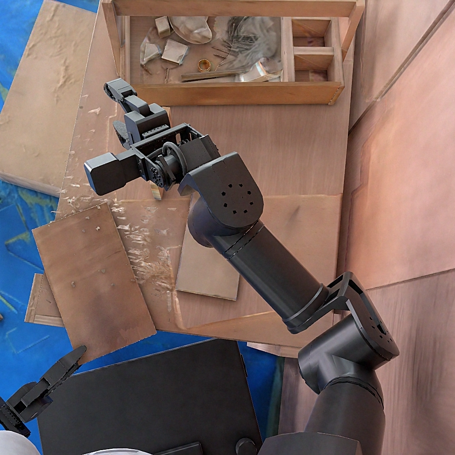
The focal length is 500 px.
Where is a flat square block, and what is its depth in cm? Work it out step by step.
Location: (173, 52)
Endpoints: (170, 62), (178, 42)
Span in pixels = sqrt((178 - 170)**2 + (62 - 42)**2) = 22 px
True span ~ 5.1 cm
Depth = focal length * true span / span in pixels = 500 * 5.1 / 22 = 115.9 cm
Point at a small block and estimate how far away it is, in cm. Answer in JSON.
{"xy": [162, 24], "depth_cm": 111.6}
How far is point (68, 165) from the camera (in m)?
1.077
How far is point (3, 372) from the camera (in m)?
1.642
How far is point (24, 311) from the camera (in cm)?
168.6
